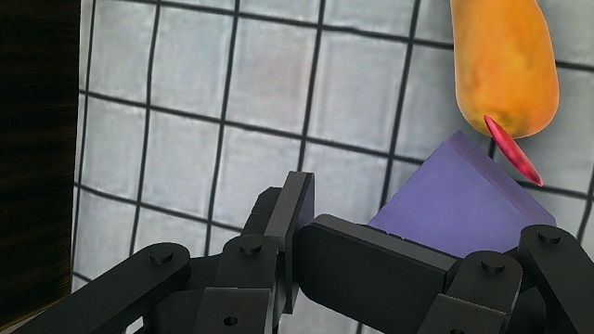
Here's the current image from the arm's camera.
In the wrist camera view, aligning the jaws with the orange rubber chicken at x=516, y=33 takes a move of 7cm right and 4cm up.
In the tool frame, the up-or-down offset from the tool line to the surface at x=481, y=50 is 4cm up.
According to the wrist camera, the surface at x=535, y=64 sits relative to the claw's center line at 3cm up.
Relative to the gripper's fingertips, the surface at x=413, y=239 is positioned 4cm right, 2cm down and 2cm forward.
Measured left/right from the fingertips, the surface at x=535, y=64 sits 7cm right.
I need to move sideways to line up with the surface at x=481, y=50, and the move is 6cm right.
